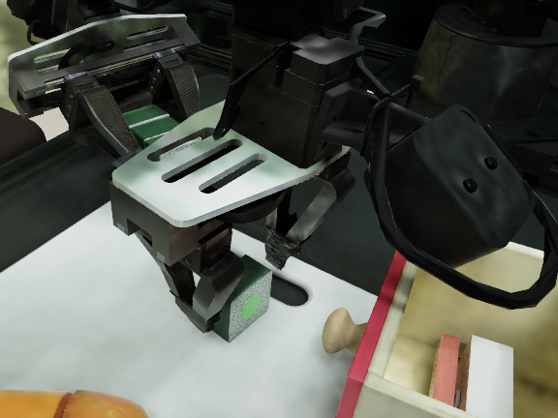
What's the as-the-crow-flies distance from the red block at (438,387) to the spot at (19,85)? Use centimeters. Tell me briefly. Answer: I get 31.4 centimetres.
If I'm looking through this camera, how far away is the red block at (438,387)? Use centimeters. Tell me briefly. Answer: It's about 25.5 centimetres away.
Of the two, the spot at (307,82) and the spot at (22,352), which one is farther back? Tell me briefly. Answer: The spot at (22,352) is the more distant one.
Is it the case that the spot at (19,85) is closer to the camera than the spot at (23,358)? (Y/N) Answer: N.
Measure the spot at (360,119) to the spot at (307,82), straight line. Use centimeters. Tell me briefly. Answer: About 2.6 centimetres, straight-line.
Depth estimate for the spot at (360,119), please. Use centimeters. Tell me briefly. Answer: Looks like 19.5 centimetres.
What's the range from the camera to the spot at (116,120)? Use centimeters. Tell me briefly. Answer: Somewhere near 34.5 centimetres.
